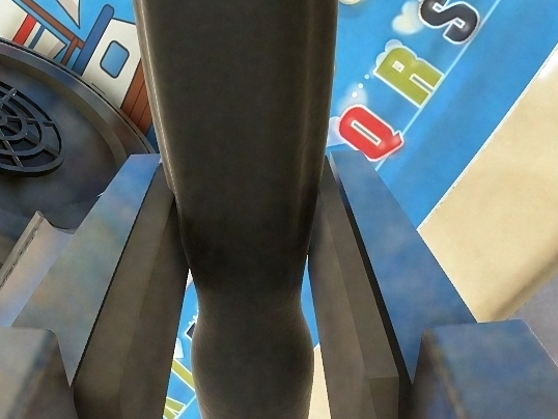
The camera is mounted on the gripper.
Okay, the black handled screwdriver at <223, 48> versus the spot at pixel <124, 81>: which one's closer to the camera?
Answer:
The black handled screwdriver at <223, 48>
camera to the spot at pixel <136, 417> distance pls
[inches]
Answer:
About 1.6 inches
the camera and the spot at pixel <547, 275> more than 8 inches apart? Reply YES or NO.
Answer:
YES
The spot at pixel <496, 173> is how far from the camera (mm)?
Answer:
About 420 millimeters
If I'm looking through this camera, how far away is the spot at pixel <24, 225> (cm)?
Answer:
About 13.3 centimeters
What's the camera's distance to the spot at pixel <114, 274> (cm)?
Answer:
About 4.7 centimeters
